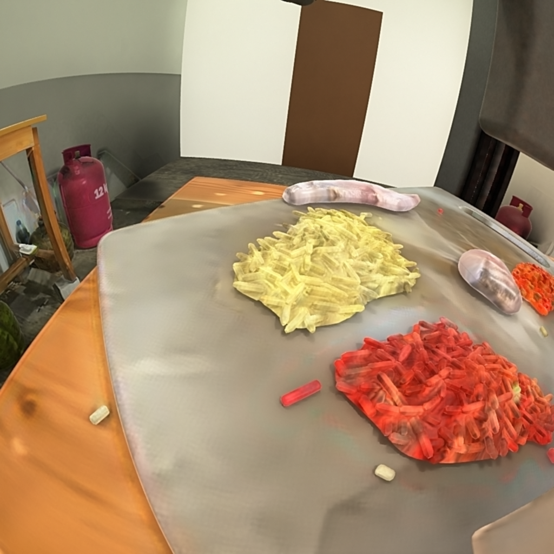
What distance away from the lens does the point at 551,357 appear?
0.313 ft

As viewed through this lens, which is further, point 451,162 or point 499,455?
point 451,162

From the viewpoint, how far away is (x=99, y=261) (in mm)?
122

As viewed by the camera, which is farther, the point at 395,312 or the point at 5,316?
the point at 5,316

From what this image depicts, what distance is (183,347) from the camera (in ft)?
0.297

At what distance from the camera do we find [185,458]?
60mm

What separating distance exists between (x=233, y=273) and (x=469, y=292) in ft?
0.446

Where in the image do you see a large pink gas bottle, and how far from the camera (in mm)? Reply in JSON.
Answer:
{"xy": [78, 166], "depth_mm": 1123}

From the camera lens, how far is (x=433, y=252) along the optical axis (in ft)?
0.546

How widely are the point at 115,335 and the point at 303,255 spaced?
0.088 metres

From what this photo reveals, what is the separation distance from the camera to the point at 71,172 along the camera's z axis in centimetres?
110.1

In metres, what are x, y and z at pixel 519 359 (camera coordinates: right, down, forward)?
(0.123, 0.042, 0.095)

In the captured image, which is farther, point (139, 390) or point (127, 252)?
point (127, 252)

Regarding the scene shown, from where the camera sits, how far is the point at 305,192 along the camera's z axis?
7.45 inches

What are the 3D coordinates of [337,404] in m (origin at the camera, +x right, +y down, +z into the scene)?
(0.019, 0.041, 0.079)

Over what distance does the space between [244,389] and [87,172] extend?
5.248ft

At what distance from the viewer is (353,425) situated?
73mm

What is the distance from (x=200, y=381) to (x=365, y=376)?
0.176 feet
